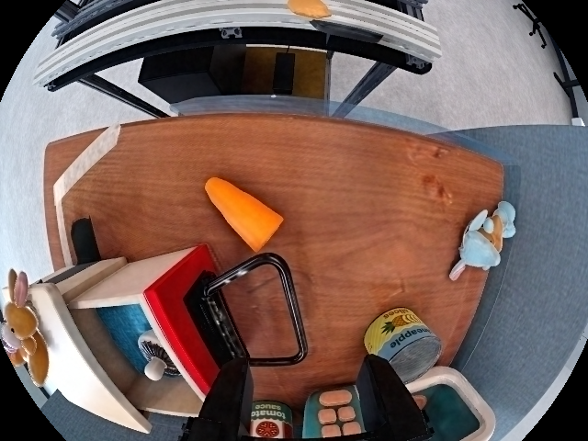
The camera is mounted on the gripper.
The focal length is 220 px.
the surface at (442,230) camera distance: 18 cm
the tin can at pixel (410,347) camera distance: 14 cm
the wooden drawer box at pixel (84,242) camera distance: 16 cm
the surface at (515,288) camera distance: 18 cm
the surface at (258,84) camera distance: 59 cm
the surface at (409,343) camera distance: 14 cm
